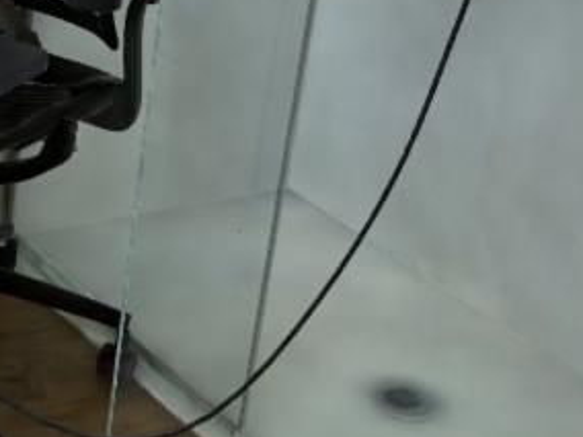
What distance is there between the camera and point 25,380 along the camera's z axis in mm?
2472

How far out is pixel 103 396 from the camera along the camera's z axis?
8.089ft

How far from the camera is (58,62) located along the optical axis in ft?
8.03

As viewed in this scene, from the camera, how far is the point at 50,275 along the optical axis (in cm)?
277.0

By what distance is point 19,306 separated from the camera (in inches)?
105.78

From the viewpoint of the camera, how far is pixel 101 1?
0.88 m
